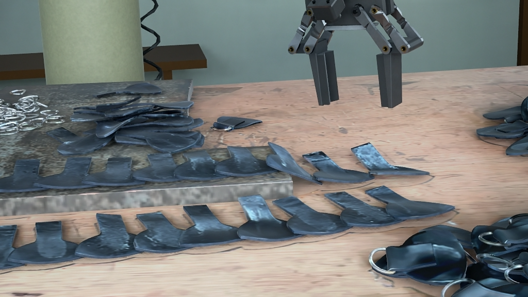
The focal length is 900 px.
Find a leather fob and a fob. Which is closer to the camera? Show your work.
Leather fob: pixel (237, 123), depth ≈ 95.8 cm
Fob: pixel (443, 256), depth ≈ 57.0 cm
Comparison: 57.0 < 95.8
Closer: fob
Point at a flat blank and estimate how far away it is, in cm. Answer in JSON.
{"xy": [70, 174], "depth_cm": 75.3}
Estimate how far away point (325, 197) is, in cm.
73.1
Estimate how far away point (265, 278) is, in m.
0.581
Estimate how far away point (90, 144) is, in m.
0.837
